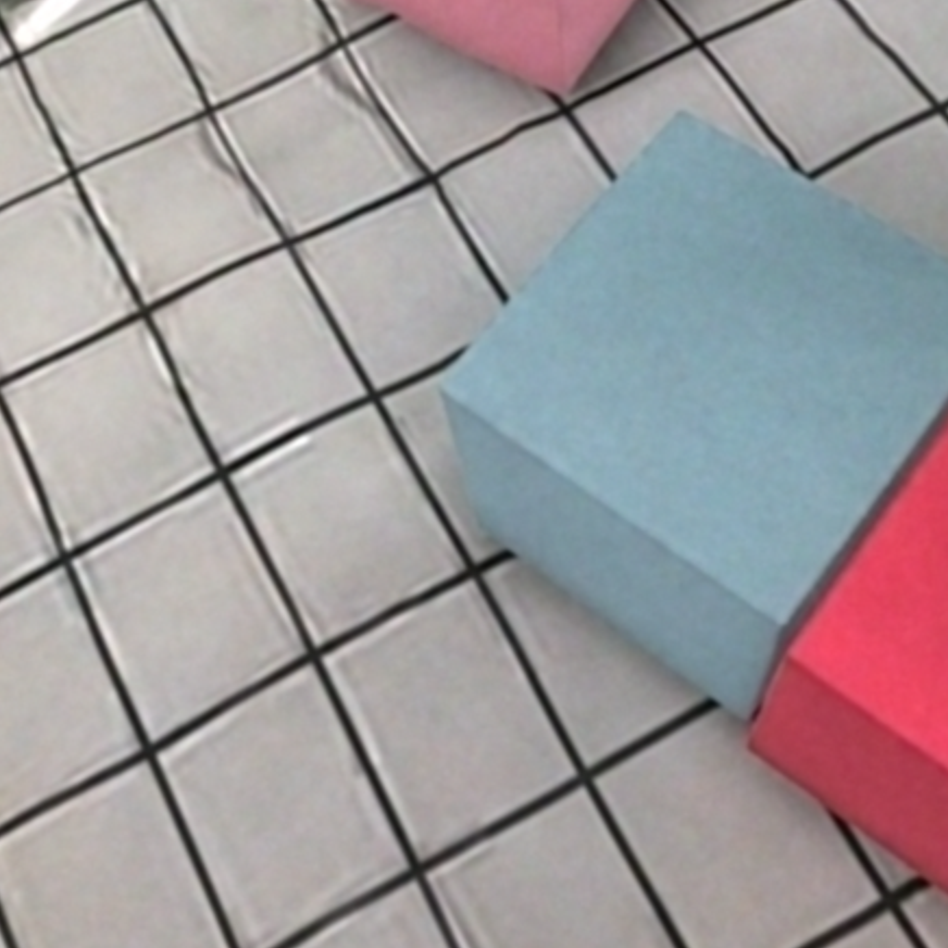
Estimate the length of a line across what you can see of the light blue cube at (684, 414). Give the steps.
True size ~ 9.4 cm
Endpoints: (567, 591), (833, 193)
Apparent size = sqrt((833 - 567)**2 + (591 - 193)**2) = 479 px
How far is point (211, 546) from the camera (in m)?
0.300
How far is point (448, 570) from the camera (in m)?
0.292
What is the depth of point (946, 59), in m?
0.341
